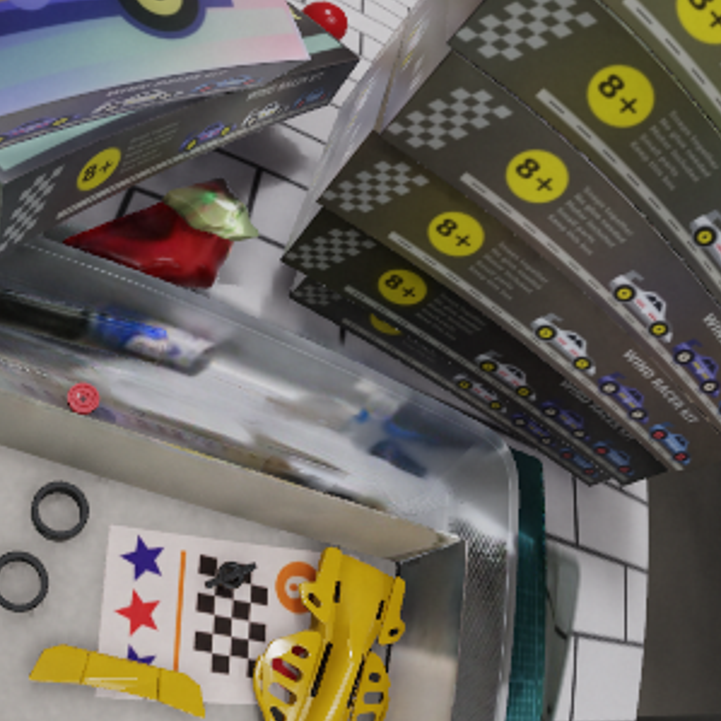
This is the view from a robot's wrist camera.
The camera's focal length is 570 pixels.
Input: I want the one farther from the camera, pixel (136, 396) or the colourful sticker sheet near (218, 649).
Output: When pixel (136, 396) and the colourful sticker sheet near (218, 649) are compared by camera distance, the farther is pixel (136, 396).
Input: I want the one farther from the camera, pixel (365, 543) or pixel (225, 596).
Output: When pixel (365, 543) and pixel (225, 596) are compared by camera distance, the farther is pixel (365, 543).
Input: I want the one farther from the camera, pixel (6, 201) or the yellow body shell near (360, 599).
Output: When pixel (6, 201) and the yellow body shell near (360, 599) are compared by camera distance, the farther is the yellow body shell near (360, 599).
Input: I want the one farther from the camera, pixel (538, 360) or pixel (698, 329).
Output: When pixel (538, 360) and pixel (698, 329) are compared by camera distance, the farther is pixel (538, 360).
Input: How far away does the dark car kit box near (461, 244) sit from the point where this was shot?
Output: The dark car kit box near (461, 244) appears at a camera distance of 21.5 cm.
Input: Say the depth of pixel (331, 502).
Output: Looking through the camera, pixel (331, 502) is about 20.6 cm away.
